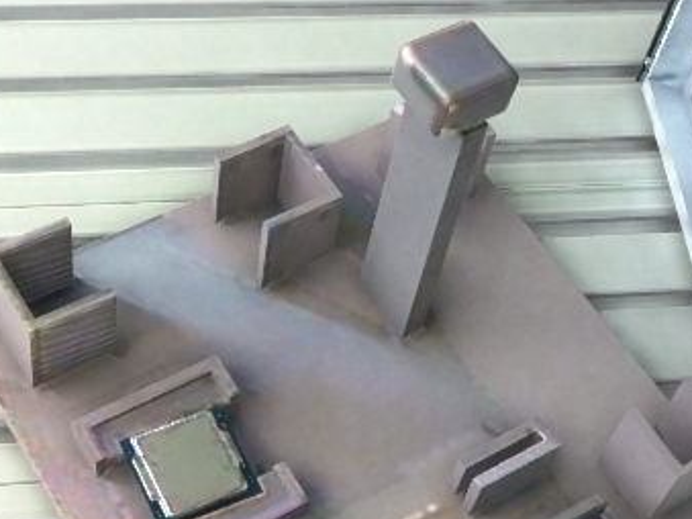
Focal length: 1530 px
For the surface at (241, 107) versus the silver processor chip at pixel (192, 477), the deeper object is the surface at (241, 107).
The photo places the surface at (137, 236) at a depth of 585 mm.
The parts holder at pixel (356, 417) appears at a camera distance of 552 mm.
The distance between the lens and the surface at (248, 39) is 657 mm.
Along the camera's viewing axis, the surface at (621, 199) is 633 mm out.
